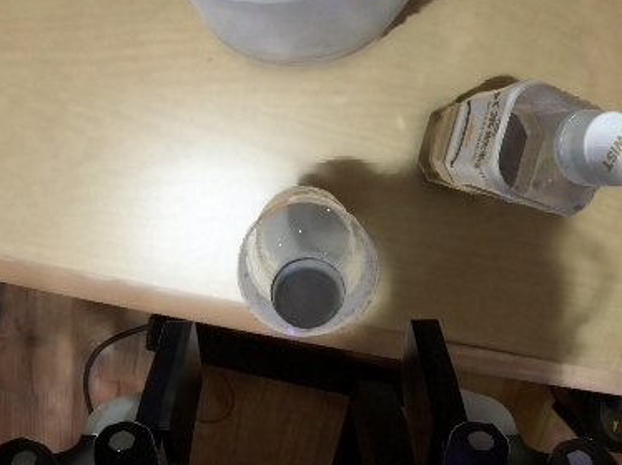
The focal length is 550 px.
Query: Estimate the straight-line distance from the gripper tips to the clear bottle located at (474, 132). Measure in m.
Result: 0.19 metres
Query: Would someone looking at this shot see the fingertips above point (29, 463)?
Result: yes
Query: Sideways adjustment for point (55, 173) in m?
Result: left by 0.19 metres
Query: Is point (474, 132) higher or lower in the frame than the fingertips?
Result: higher
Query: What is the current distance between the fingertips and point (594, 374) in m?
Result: 0.40 metres
